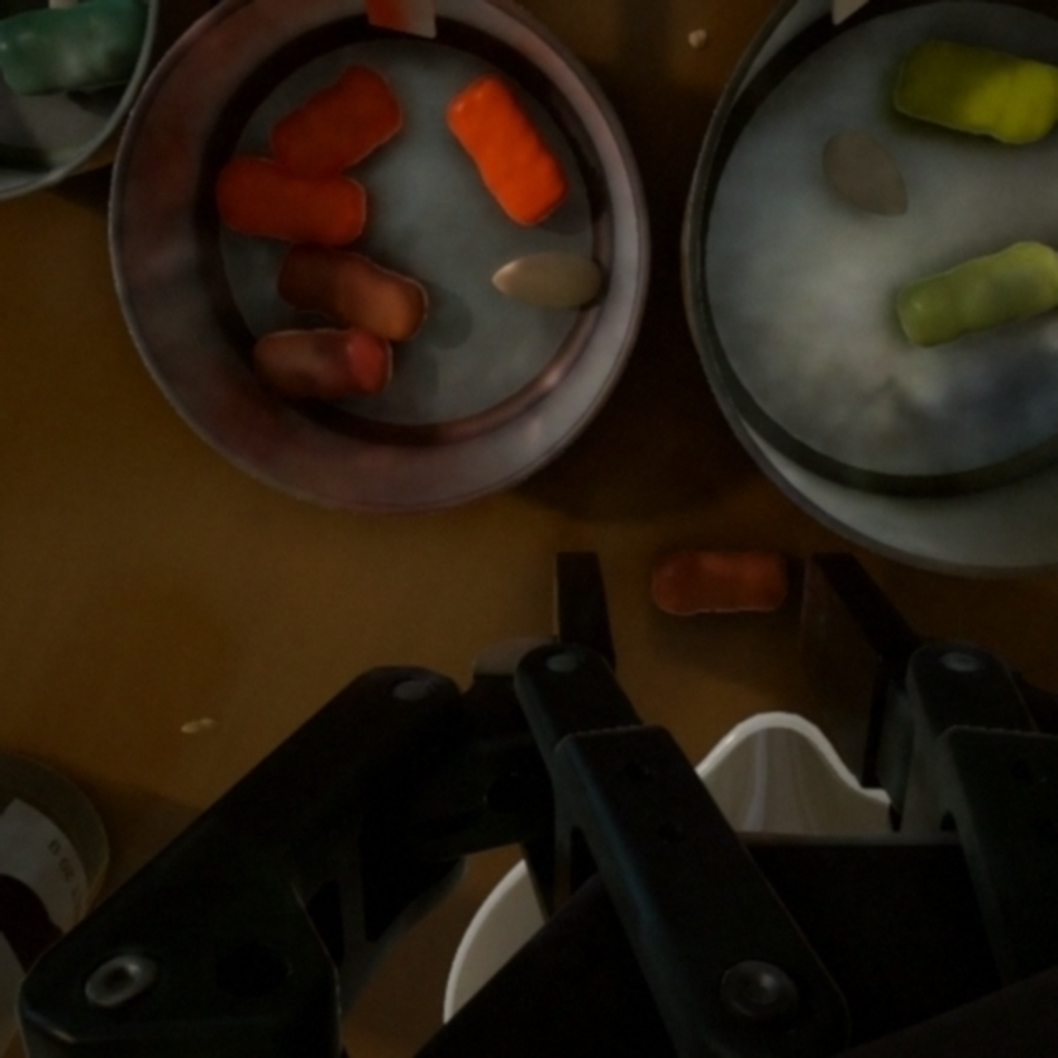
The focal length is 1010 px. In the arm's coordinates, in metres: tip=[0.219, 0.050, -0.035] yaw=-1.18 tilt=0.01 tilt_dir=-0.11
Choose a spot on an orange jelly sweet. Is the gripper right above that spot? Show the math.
Orange jelly sweet: at (752, 584)
Spot straight below the gripper: (692, 587)
Offset right in the image ≈ 0.011 m
Offset up in the image ≈ 0.001 m
Image right, in the arm's axes = (cos(yaw), sin(yaw)) = (cos(-1.18), sin(-1.18)) = (0.381, -0.925)
Image up, in the arm's axes = (-sin(yaw), cos(yaw)) = (0.925, 0.381)
Move = offset right * image right + offset up * image up = 0.011 * (0.381, -0.925) + 0.001 * (0.925, 0.381) = (0.005, -0.010) m
New position = tip + move = (0.219, 0.050) + (0.005, -0.010) = (0.224, 0.040) m
Distance to move = sqrt(0.005^2 + (-0.010)^2) = 0.011 m
Lined up (within 0.02 m)? 0.011 < 0.02, so yes
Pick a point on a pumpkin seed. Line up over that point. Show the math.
Pumpkin seed: at (544, 271)
Spot straight below the gripper: (692, 587)
Offset right in the image ≈ -0.026 m
Offset up in the image ≈ 0.054 m
Image right, in the arm's axes = (cos(yaw), sin(yaw)) = (cos(-1.18), sin(-1.18)) = (0.381, -0.925)
Image up, in the arm's axes = (-sin(yaw), cos(yaw)) = (0.925, 0.381)
Move = offset right * image right + offset up * image up = -0.026 * (0.381, -0.925) + 0.054 * (0.925, 0.381) = (0.040, 0.045) m
New position = tip + move = (0.219, 0.050) + (0.040, 0.045) = (0.259, 0.095) m
Distance to move = sqrt(0.040^2 + 0.045^2) = 0.060 m
Lined up before moving (within 0.02 m)? 0.060 >= 0.02, so no
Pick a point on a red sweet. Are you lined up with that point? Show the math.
Red sweet: at (331, 118)
Spot straight below the gripper: (692, 587)
Offset right in the image ≈ -0.058 m
Offset up in the image ≈ 0.077 m
Image right, in the arm's axes = (cos(yaw), sin(yaw)) = (cos(-1.18), sin(-1.18)) = (0.381, -0.925)
Image up, in the arm's axes = (-sin(yaw), cos(yaw)) = (0.925, 0.381)
Move = offset right * image right + offset up * image up = -0.058 * (0.381, -0.925) + 0.077 * (0.925, 0.381) = (0.049, 0.083) m
New position = tip + move = (0.219, 0.050) + (0.049, 0.083) = (0.268, 0.133) m
Distance to move = sqrt(0.049^2 + 0.083^2) = 0.096 m
Lined up (within 0.02 m)? 0.096 >= 0.02, so no
